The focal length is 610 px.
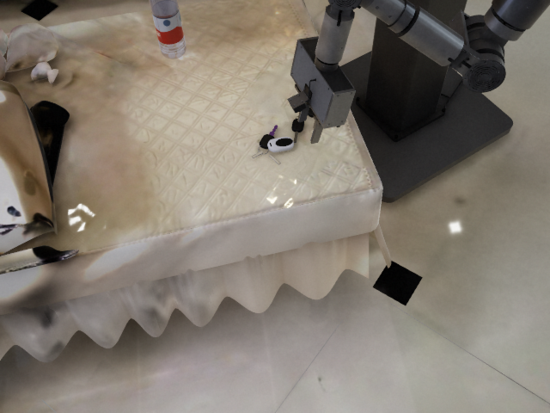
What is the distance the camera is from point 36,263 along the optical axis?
113.1 centimetres

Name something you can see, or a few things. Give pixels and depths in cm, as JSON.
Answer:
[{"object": "crumpled white tissue", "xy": [45, 73], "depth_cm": 141.0}, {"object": "plastic water bottle", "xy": [163, 19], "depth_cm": 135.5}]

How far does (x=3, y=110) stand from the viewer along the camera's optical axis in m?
1.224

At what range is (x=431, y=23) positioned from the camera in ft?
3.355

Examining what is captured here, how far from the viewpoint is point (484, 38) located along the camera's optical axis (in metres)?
1.105

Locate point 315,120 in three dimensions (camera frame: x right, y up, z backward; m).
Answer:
(0.075, 0.159, -1.123)

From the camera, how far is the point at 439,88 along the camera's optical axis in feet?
5.597

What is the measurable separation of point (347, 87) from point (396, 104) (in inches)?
26.45

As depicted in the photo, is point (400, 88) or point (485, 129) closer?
point (400, 88)

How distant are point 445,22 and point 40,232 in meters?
1.045

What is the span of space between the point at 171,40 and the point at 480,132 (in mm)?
925

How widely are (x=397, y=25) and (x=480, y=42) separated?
187mm

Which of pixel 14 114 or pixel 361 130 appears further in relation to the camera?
pixel 361 130

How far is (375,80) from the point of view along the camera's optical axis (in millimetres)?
1716

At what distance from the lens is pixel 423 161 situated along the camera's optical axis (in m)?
1.716

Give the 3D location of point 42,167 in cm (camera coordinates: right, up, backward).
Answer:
(-46.4, 7.8, -121.7)

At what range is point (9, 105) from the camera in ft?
4.076
